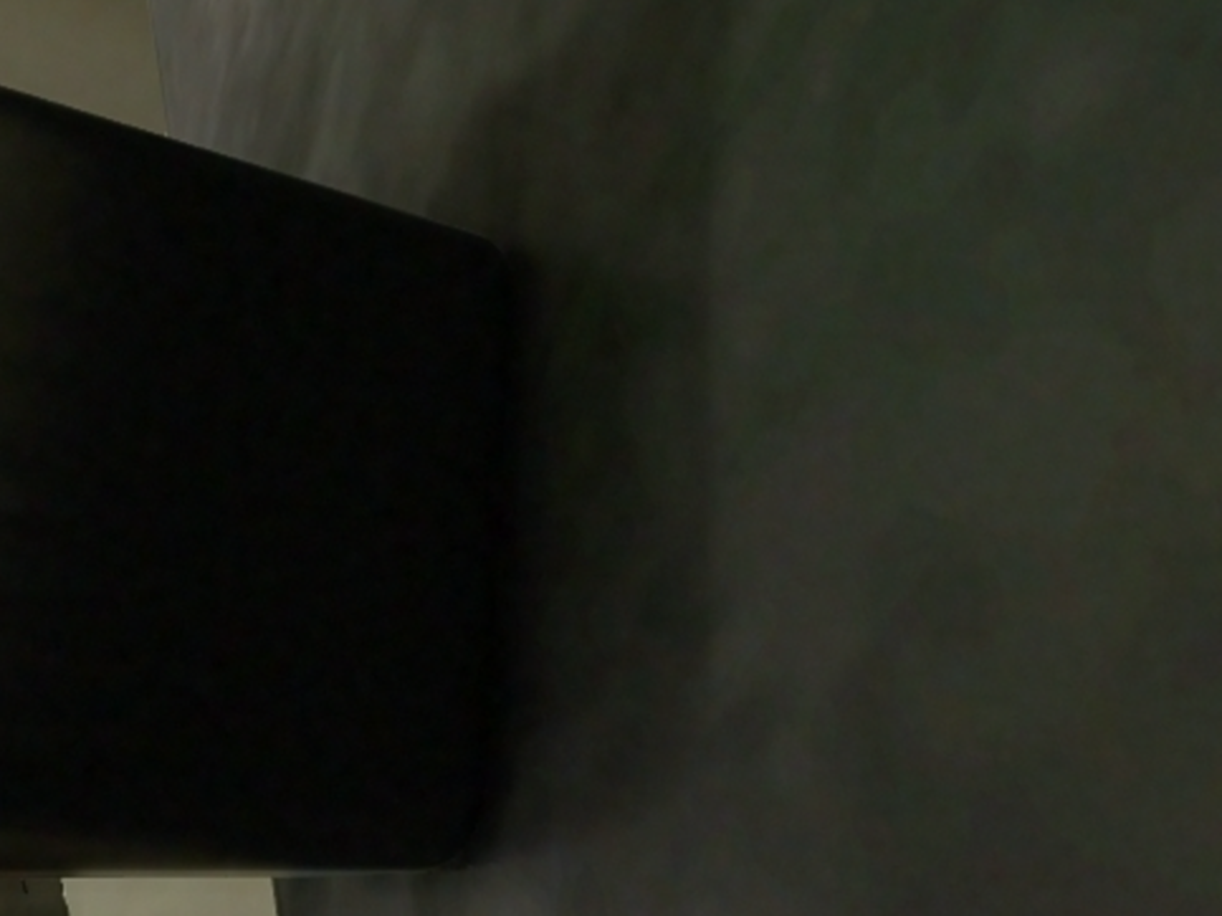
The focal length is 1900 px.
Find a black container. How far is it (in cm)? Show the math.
Position in the image: (231, 408)
Endpoints: (94, 877), (214, 152)
Apparent span = √((214 − 94)² + (877 − 152)²) = 735 px
Actual span ≈ 13.4 cm
Distance from the camera = focal length × actual span ÷ apparent span = 1900 × 13.4 ÷ 735 = 34.6 cm
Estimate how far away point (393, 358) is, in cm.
36.8
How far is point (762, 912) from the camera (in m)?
0.272
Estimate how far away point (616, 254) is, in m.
0.350
